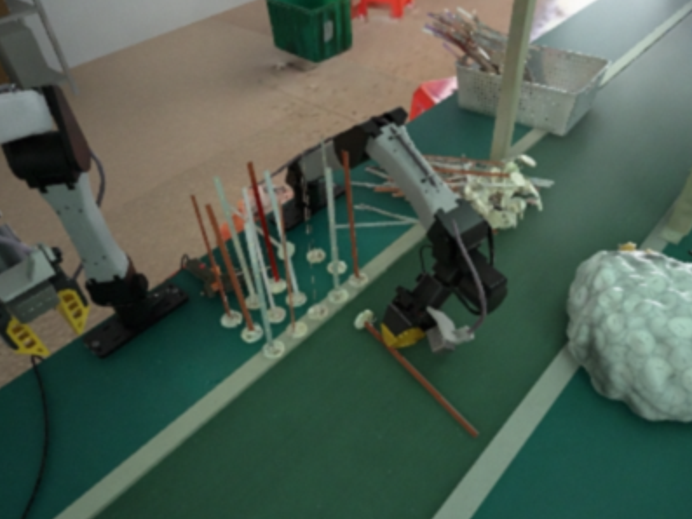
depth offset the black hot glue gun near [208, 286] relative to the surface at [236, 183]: -164.3 cm
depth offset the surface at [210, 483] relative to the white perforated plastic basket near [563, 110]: -60.4 cm
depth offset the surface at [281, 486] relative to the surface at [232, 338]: -21.4 cm
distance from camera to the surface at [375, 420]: 87.7 cm
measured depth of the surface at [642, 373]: 78.7 cm
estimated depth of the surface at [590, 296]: 89.6 cm
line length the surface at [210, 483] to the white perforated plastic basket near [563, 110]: 122.3 cm
